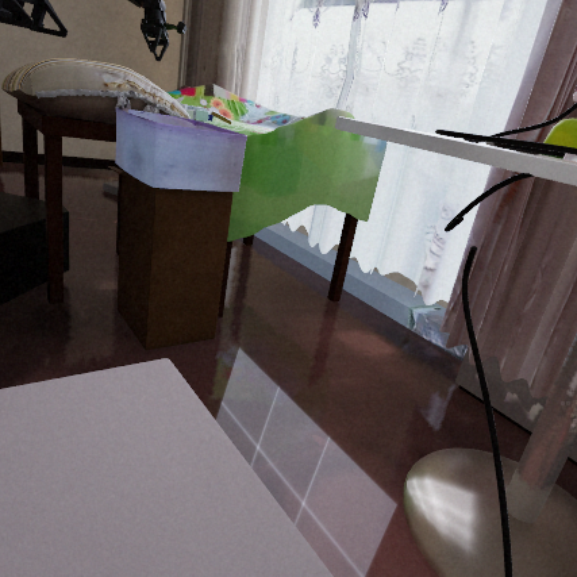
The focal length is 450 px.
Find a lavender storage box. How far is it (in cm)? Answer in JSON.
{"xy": [165, 147], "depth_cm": 105.7}
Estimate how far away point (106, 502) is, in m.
0.395
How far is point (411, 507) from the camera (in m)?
0.886
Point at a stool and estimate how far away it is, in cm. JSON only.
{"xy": [53, 135], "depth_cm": 122.8}
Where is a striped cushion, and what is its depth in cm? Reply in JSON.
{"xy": [102, 99], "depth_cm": 120.1}
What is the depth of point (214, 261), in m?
1.278
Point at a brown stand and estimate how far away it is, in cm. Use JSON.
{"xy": [156, 253], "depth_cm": 116.2}
